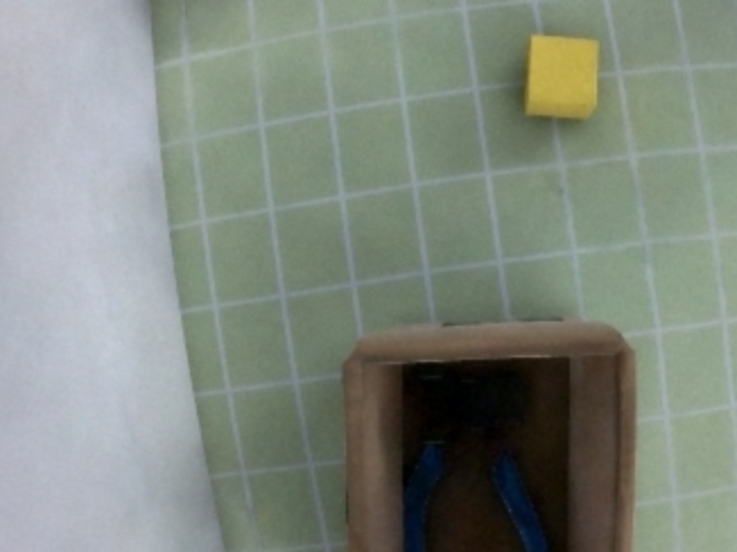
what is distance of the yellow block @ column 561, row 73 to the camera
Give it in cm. Roughly 35.5 centimeters
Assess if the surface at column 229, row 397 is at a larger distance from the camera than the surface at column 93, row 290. Yes
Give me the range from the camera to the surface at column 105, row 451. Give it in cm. Roughly 30.7 centimeters
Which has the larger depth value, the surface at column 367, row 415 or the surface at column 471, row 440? The surface at column 471, row 440
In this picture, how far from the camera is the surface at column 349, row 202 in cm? Roughly 40.4 centimeters
